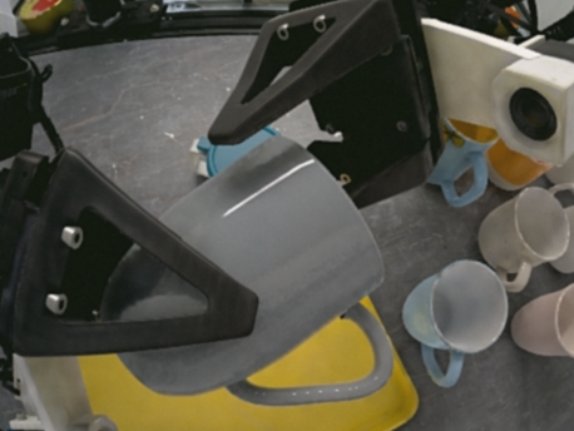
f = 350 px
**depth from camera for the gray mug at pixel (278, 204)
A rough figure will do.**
about 11 centimetres

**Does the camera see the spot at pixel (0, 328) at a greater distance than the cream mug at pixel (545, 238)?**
no

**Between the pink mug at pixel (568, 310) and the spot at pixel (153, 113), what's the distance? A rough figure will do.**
about 60 centimetres

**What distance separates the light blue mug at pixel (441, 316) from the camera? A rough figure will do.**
about 36 centimetres

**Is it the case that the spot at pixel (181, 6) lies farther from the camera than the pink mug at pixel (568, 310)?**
yes

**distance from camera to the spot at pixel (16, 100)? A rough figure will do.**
about 16 centimetres

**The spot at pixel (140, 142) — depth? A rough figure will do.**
about 43 centimetres

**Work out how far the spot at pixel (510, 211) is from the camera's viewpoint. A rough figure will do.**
about 33 centimetres

